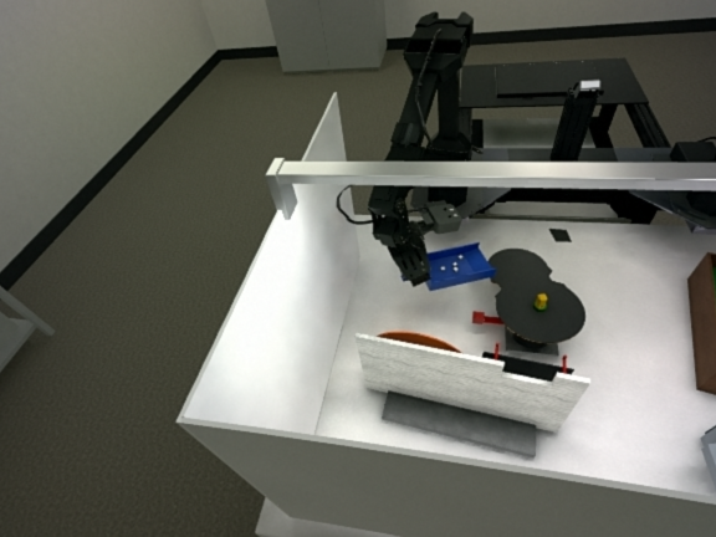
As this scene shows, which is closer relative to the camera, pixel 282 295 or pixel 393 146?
pixel 282 295

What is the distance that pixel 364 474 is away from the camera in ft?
1.311

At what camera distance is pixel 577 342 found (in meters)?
0.873

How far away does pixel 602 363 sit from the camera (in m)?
0.836

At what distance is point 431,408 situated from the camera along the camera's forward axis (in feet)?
2.620

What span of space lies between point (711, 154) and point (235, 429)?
1218 millimetres

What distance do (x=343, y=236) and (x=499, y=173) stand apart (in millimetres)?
489

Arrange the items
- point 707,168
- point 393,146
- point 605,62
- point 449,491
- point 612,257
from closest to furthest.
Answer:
point 449,491, point 707,168, point 393,146, point 612,257, point 605,62

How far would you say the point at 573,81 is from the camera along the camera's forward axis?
1.355 metres

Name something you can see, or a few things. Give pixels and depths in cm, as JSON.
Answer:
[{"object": "figure-eight board", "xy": [525, 282], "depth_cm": 87.2}, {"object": "scoop", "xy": [471, 267], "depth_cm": 85.5}]

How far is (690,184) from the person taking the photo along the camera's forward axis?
0.424 m

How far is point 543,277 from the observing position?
87.5 centimetres

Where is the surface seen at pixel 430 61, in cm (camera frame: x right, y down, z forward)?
(12.1, -34.6, 68.5)

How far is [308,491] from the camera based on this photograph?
0.515m

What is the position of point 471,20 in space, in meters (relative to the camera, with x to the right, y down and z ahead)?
(0.191, -0.418, 0.692)

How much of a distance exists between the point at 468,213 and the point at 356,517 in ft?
2.328

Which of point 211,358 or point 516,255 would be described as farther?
point 516,255

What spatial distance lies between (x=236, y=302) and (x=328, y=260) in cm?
36.6
